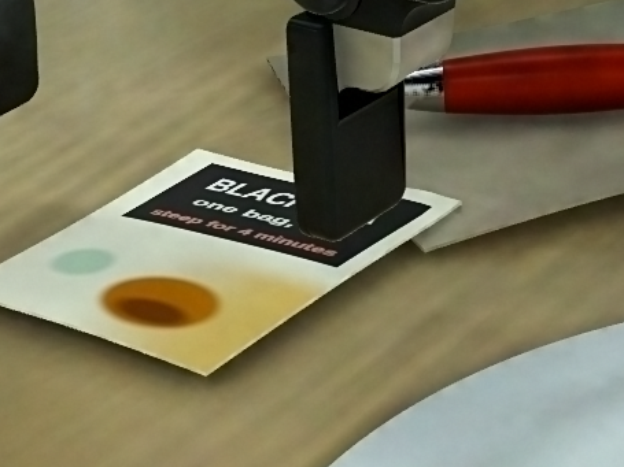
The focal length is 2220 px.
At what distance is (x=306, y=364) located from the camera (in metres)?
0.353

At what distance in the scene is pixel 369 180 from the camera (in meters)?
0.354

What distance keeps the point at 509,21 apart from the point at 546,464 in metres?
0.195

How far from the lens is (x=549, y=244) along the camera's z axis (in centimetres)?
38.4

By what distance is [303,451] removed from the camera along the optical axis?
33.0 centimetres

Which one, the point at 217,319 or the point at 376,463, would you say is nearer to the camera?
the point at 376,463

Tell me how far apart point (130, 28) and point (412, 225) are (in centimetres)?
13.0

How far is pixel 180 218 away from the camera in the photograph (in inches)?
15.48

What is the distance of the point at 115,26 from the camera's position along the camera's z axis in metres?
0.494

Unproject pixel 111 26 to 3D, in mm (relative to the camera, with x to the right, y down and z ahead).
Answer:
(-45, -46, 494)

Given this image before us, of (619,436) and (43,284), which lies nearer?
(619,436)

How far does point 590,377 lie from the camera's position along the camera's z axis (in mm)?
334

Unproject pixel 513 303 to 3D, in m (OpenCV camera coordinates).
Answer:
(0.033, 0.012, 0.366)

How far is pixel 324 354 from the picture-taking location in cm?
35.5

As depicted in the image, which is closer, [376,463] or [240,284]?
[376,463]

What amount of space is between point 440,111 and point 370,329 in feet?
0.245

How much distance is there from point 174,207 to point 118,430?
0.069 meters
